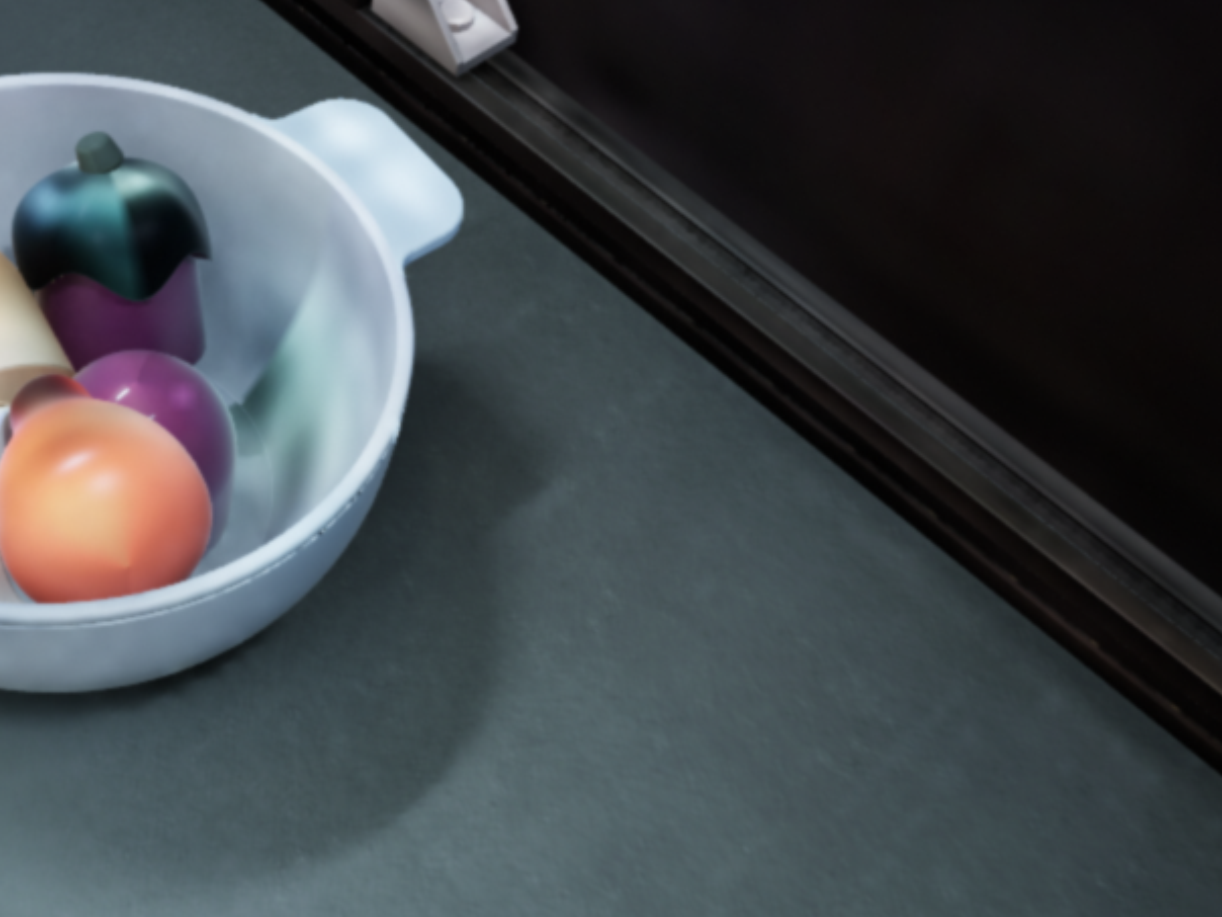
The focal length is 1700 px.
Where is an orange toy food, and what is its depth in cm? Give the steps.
Location: (110, 466)
Edges: (102, 401), (102, 599)
Apparent span = 599 - 401 = 198 px
Actual span: about 3.1 cm
Depth = focal length * actual span / apparent span = 1700 * 3.1 / 198 = 26.6 cm
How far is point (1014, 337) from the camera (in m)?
0.344
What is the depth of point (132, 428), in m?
0.262
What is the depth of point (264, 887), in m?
0.297
